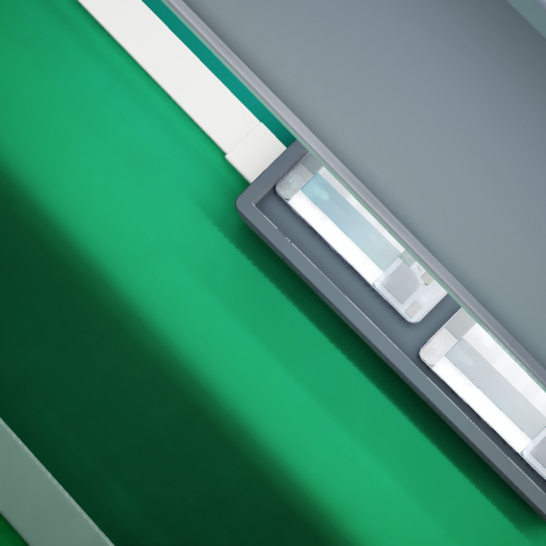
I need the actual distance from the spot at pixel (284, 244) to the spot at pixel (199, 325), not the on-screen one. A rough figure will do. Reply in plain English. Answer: Around 0.1 metres.
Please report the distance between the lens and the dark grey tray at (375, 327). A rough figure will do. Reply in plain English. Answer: Maybe 1.3 metres.
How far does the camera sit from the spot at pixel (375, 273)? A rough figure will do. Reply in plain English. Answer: Depth: 1.3 metres.
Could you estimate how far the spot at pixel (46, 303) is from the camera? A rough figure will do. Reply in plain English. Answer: Depth: 1.3 metres.
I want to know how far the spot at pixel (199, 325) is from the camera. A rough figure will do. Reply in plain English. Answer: Around 1.3 metres.
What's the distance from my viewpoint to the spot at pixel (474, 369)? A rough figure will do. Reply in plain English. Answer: I'd say 1.2 metres.
